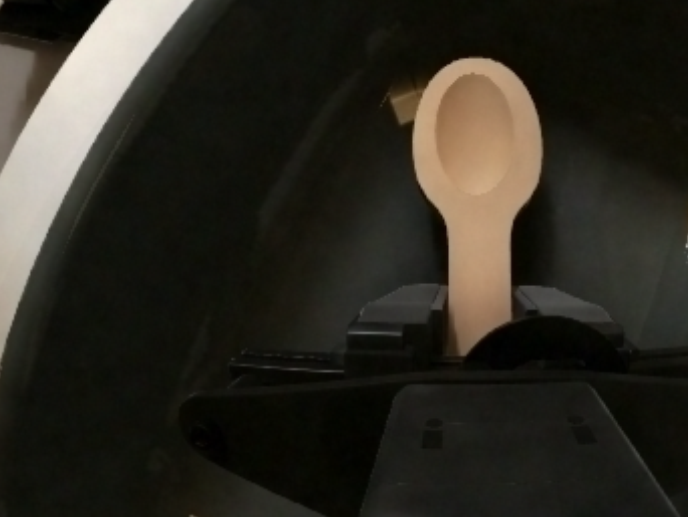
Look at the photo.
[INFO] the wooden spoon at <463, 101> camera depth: 4.9 inches
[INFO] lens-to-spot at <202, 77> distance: 4.1 inches
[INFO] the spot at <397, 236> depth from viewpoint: 5.4 inches
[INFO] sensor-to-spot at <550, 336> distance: 2.6 inches
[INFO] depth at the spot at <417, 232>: 5.4 inches
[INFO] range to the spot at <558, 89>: 5.3 inches
